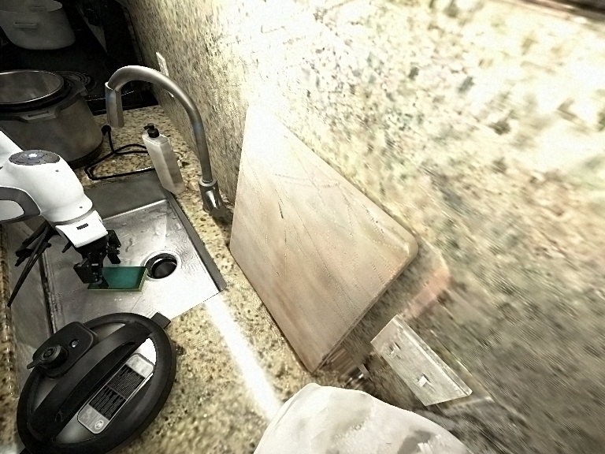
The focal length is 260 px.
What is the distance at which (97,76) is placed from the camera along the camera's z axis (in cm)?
107.3

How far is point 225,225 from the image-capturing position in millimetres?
735

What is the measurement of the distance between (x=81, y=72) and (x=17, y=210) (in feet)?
2.973

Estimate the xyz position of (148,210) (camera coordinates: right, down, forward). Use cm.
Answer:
(-54.4, -5.7, 92.4)

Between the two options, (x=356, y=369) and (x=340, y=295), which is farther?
(x=356, y=369)

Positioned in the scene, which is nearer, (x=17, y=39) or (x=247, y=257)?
(x=247, y=257)

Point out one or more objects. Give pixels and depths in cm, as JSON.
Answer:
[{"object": "black power cord", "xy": [108, 129], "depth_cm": 89.6}, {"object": "faucet", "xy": [216, 200], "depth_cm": 64.4}, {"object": "pressure cooker lid", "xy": [115, 354], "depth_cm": 44.9}, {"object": "soap bottle", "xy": [168, 180], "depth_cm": 74.6}, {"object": "wooden cutting board", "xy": [309, 258], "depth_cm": 41.6}]

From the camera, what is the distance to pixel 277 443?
321 mm

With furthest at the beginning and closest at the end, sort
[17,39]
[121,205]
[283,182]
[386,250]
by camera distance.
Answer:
[17,39]
[121,205]
[283,182]
[386,250]

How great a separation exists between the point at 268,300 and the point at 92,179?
644 mm

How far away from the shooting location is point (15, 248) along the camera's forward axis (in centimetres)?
66.6

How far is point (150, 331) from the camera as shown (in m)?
0.492

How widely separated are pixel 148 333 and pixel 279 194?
356 millimetres

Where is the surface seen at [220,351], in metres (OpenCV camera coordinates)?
(-0.165, 0.251, 0.529)

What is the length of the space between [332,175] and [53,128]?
0.800m

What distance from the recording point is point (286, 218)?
43.7cm

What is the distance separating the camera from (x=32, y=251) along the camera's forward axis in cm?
56.1

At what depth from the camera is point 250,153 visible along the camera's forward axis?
46.5 cm
